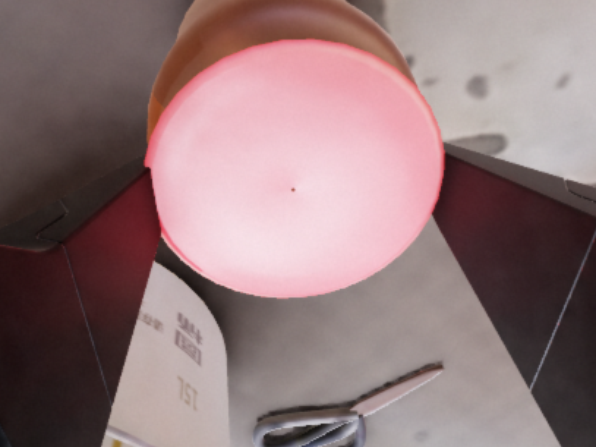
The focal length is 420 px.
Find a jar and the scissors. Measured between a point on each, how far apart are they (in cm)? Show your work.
Jar: at (281, 157), depth ~ 9.4 cm
Scissors: at (328, 427), depth ~ 35.4 cm
Gap across the image ~ 23.2 cm
Depth gap = 35.4 - 9.4 = 26.0 cm
Straight-line distance = sqrt(gap across the image**2 + depth gap**2) = sqrt(23.2**2 + 26.0**2) = 34.8 cm
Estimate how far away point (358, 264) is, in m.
0.108
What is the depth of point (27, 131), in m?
0.234
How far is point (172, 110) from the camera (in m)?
0.088
